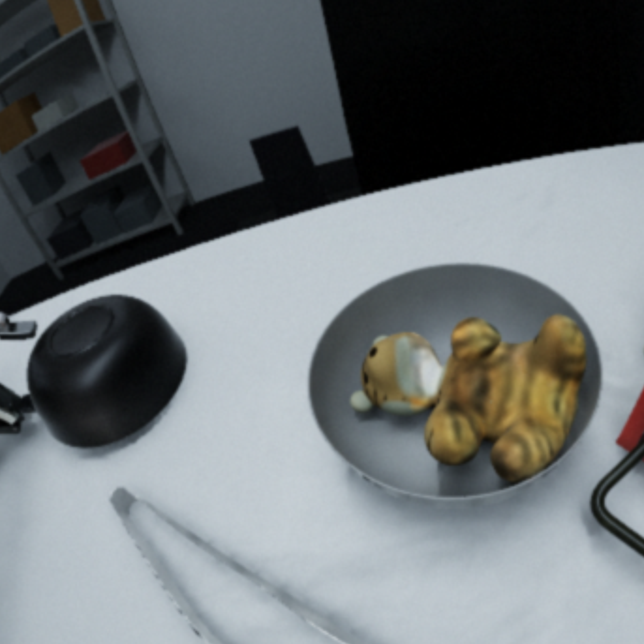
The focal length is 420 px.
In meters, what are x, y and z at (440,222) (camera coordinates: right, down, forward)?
(0.130, -0.110, 0.439)

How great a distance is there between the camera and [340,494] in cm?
25.2

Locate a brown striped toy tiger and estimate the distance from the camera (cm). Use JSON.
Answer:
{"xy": [507, 378], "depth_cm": 21.5}

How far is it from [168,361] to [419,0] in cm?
74.0

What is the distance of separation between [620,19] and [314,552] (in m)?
1.075

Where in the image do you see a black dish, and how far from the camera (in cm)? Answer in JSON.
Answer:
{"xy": [109, 355], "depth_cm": 31.0}

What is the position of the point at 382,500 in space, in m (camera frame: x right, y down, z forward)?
(0.036, 0.111, 0.241)

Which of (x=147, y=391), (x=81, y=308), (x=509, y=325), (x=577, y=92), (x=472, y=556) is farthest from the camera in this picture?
(x=577, y=92)

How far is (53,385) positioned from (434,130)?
799 millimetres

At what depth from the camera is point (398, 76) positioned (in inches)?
27.84

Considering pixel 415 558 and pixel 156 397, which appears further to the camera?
pixel 156 397

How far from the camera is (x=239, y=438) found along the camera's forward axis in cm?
30.4

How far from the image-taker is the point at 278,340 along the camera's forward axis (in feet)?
1.216

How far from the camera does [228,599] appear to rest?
21.5 centimetres

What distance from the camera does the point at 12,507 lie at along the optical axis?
0.983ft

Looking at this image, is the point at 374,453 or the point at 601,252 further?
the point at 601,252

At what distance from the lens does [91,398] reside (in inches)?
11.67

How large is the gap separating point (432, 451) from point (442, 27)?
0.778 metres

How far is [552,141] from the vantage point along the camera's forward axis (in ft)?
2.584
